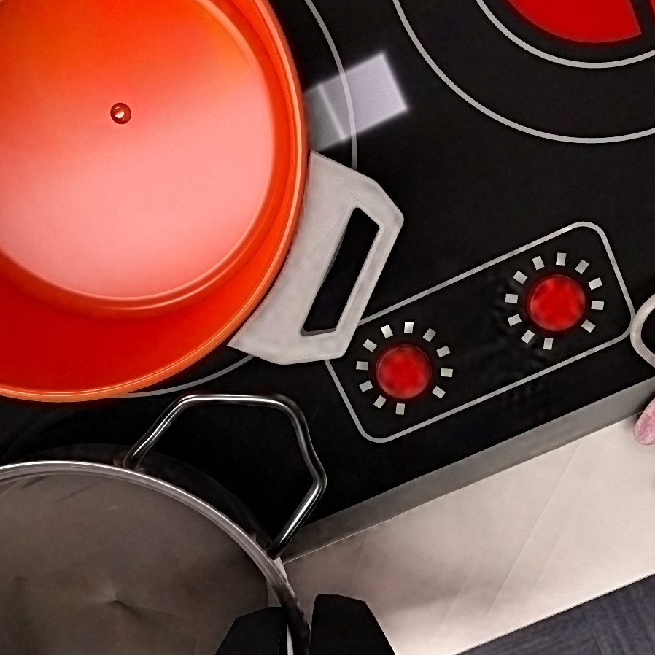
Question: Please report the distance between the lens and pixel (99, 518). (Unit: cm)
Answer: That's 18.5 cm.

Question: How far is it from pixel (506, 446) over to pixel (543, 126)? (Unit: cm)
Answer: 7.1 cm

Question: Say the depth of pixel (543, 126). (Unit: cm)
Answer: That's 16.7 cm.

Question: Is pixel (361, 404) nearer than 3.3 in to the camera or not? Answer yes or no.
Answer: No

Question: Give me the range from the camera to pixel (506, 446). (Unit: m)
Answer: 0.182 m from the camera.

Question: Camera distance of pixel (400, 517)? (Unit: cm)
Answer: Roughly 19.1 cm from the viewpoint.

